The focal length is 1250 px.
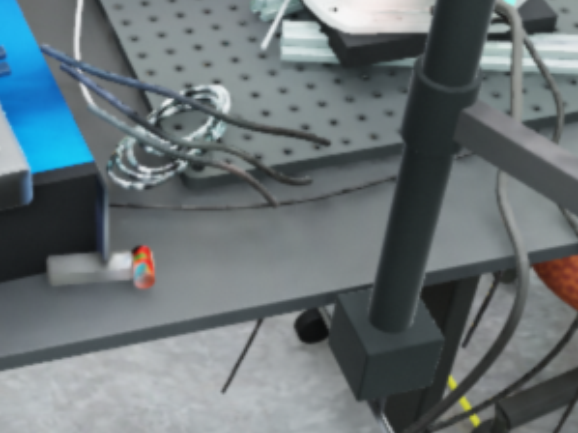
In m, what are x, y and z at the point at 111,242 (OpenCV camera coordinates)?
(-0.133, 0.020, 0.933)

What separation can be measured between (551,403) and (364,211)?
831 mm

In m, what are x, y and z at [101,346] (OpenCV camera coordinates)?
(-0.132, 0.092, 0.871)

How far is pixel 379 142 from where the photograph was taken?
103.3 cm

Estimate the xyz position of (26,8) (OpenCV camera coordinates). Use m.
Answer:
(-0.240, -0.190, 1.142)

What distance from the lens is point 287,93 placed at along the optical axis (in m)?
1.068

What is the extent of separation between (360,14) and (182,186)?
0.738 feet

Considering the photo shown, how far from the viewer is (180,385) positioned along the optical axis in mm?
1808

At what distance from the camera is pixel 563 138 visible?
1083 mm

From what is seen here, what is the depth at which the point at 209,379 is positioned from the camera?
1.821 m

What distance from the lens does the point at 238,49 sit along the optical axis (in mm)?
1108

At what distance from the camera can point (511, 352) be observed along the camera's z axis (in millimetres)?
1926

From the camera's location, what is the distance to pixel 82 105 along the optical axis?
104.9cm

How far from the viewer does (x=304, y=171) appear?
101.6cm
